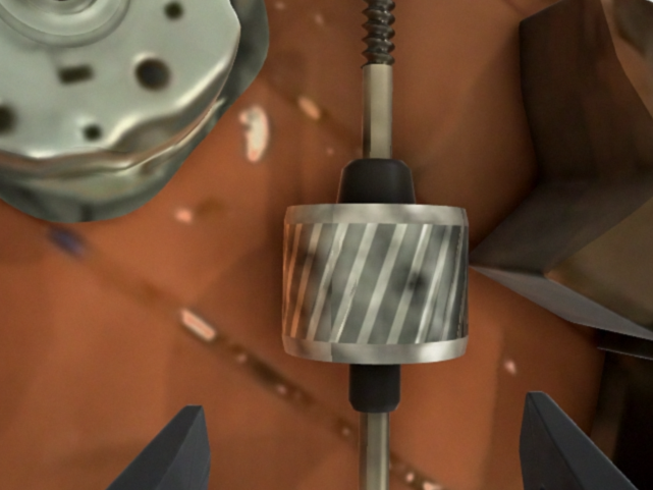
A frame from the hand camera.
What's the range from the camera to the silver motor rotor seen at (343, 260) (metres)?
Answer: about 0.15 m
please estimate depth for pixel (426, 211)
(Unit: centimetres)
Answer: about 15 cm
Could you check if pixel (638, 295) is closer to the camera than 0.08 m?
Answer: no
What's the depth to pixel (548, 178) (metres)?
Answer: about 0.20 m
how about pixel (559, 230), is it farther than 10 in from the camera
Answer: no
